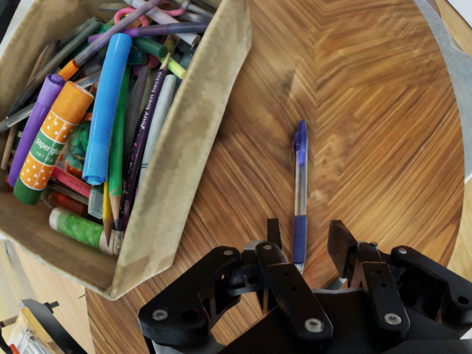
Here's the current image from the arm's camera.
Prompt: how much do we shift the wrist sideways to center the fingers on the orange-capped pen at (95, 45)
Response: 0.160 m left.

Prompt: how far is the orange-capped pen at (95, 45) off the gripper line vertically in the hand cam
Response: 0.140 m up.

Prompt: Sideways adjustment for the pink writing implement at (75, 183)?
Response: 0.175 m left.

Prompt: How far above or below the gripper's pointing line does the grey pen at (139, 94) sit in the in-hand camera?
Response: 0.094 m up.

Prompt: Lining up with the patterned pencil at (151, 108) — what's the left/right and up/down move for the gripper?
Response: 0.107 m left; 0.082 m up.

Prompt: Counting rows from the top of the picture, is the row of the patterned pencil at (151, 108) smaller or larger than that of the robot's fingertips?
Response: Smaller.

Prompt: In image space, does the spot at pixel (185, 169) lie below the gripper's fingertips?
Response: No.

